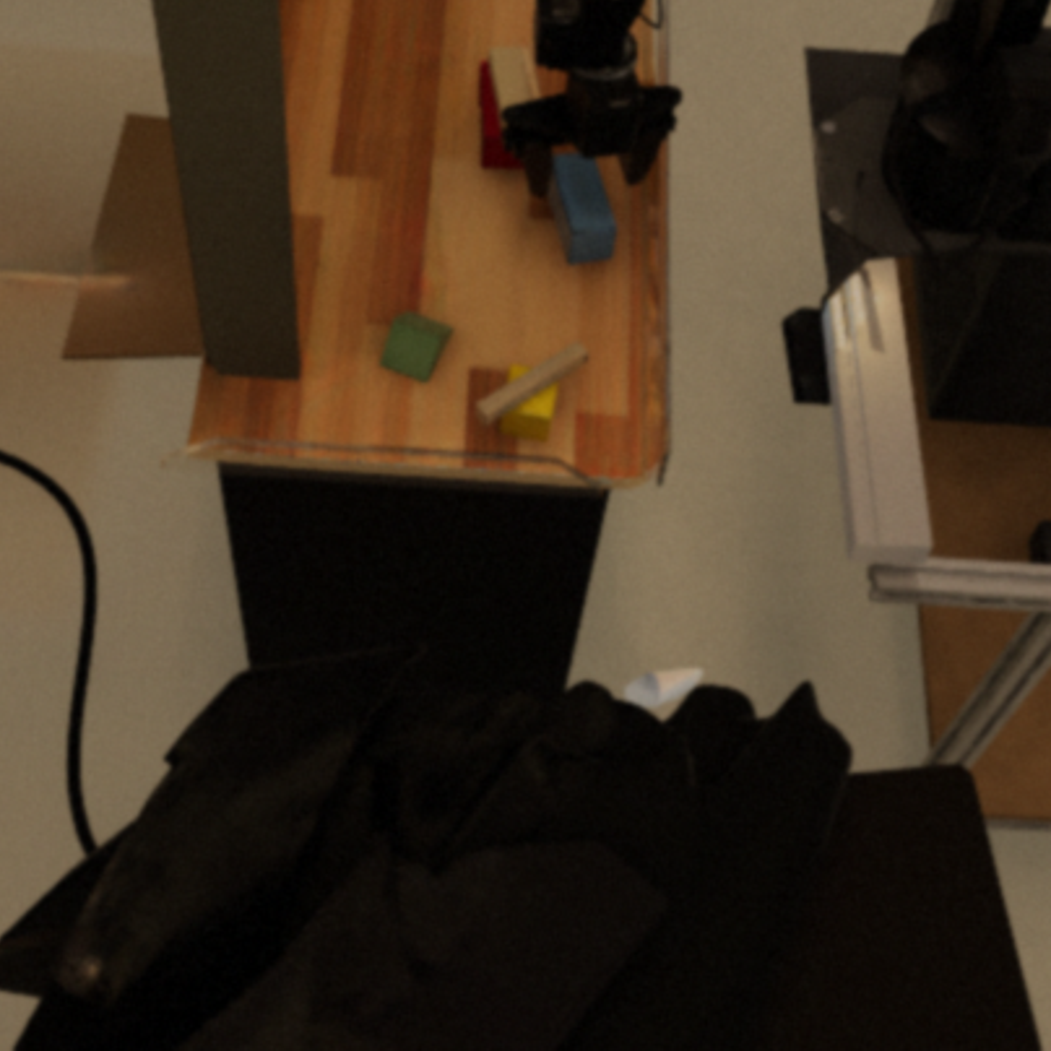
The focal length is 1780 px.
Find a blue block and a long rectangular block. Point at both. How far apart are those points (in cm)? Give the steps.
Blue block: at (594, 243), depth ≈ 102.5 cm
Long rectangular block: at (487, 407), depth ≈ 93.2 cm
Offset across the image ≈ 10.5 cm
Depth offset = 102.5 − 93.2 = 9.3 cm
Distance = √(offset across the image² + depth offset²) = √(10.5² + 9.3²) = 14.0 cm
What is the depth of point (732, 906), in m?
0.865
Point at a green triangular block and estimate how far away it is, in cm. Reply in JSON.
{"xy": [414, 336], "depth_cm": 98.0}
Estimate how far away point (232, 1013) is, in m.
0.792
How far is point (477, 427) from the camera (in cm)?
97.2
